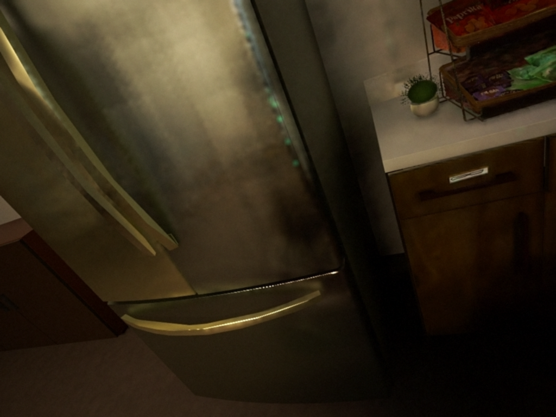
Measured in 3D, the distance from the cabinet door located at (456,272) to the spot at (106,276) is 1115 millimetres.
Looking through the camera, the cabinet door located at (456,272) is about 959 millimetres away.
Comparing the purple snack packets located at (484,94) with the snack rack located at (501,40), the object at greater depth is the purple snack packets.
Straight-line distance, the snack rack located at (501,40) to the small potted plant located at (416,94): 241 millimetres.
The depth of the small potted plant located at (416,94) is 926 millimetres.
